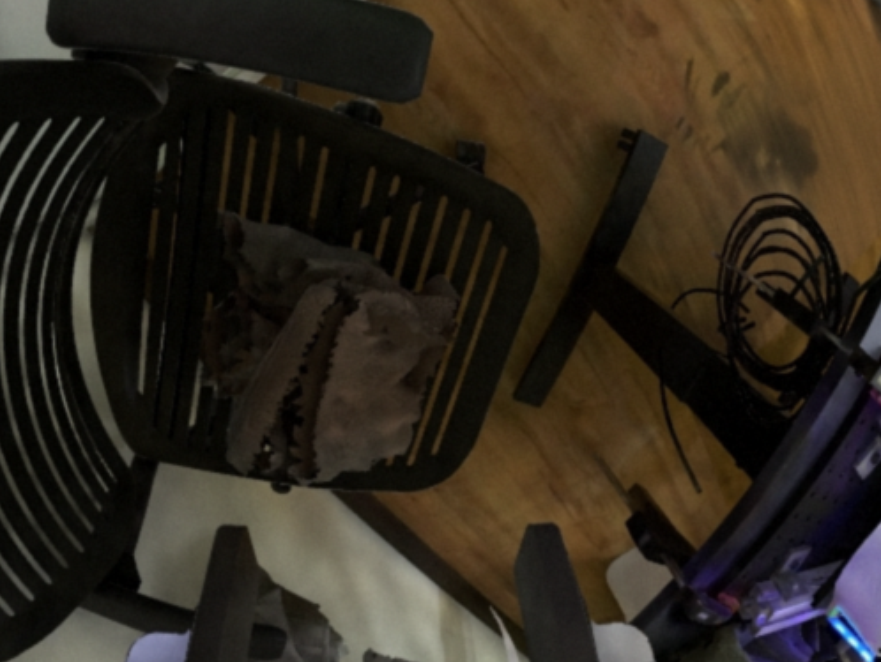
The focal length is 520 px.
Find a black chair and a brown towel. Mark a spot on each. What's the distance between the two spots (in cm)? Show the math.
Black chair: pixel (149, 34), depth ≈ 24.4 cm
Brown towel: pixel (296, 347), depth ≈ 39.5 cm
Offset across the image ≈ 19.5 cm
Depth offset = 39.5 − 24.4 = 15.1 cm
Total distance = √(offset across the image² + depth offset²) = √(19.5² + 15.1²) = 24.7 cm
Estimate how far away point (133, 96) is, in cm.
29.5
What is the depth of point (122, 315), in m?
0.58
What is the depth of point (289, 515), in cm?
91.7
